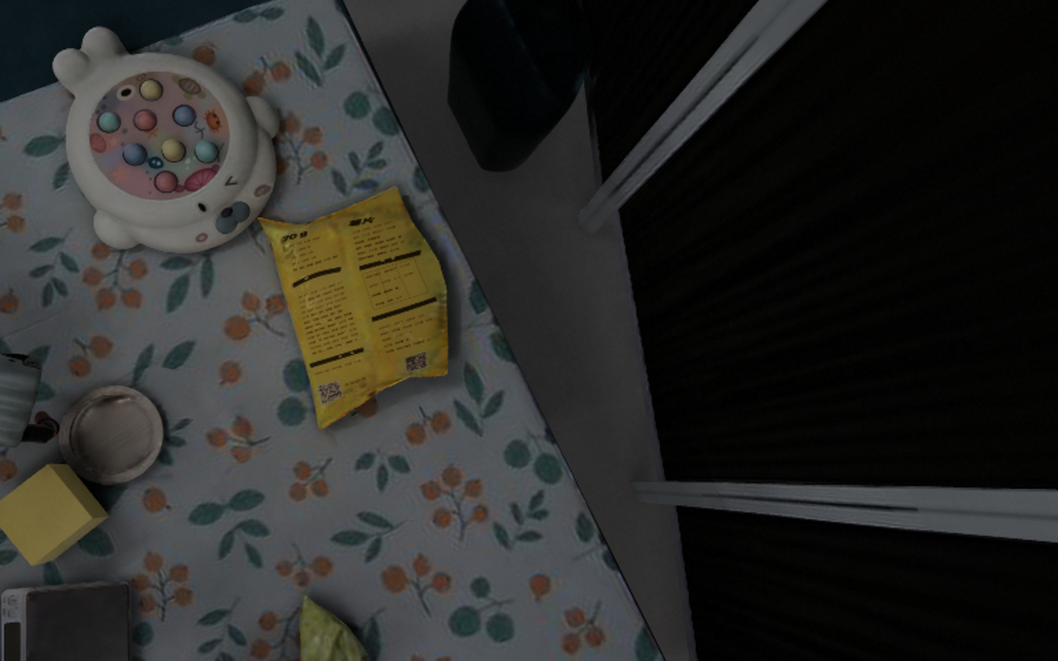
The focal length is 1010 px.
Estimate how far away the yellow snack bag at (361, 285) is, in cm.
113.2
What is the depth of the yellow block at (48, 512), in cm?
97.7
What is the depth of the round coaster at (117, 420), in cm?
101.0
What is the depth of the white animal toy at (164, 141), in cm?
102.4
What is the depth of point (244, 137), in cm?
109.0
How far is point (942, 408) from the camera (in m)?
0.893
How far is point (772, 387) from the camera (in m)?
1.240
